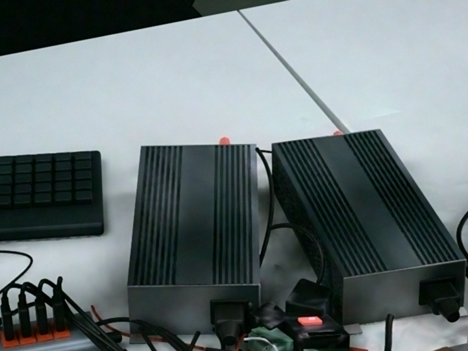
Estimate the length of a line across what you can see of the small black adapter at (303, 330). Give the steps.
True span ≈ 7.6 cm
Endpoints: (248, 337), (340, 326)
Span in pixels = √((340 - 248)² + (337 - 326)²) = 93 px
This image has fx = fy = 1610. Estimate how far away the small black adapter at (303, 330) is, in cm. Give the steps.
Distance = focal length × true span / span in pixels = 1610 × 7.6 / 93 = 131.6 cm
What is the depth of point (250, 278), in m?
1.330
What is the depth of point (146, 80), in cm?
174.5
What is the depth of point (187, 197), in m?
1.436
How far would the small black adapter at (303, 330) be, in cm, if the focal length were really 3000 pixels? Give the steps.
Distance = focal length × true span / span in pixels = 3000 × 7.6 / 93 = 245.2 cm
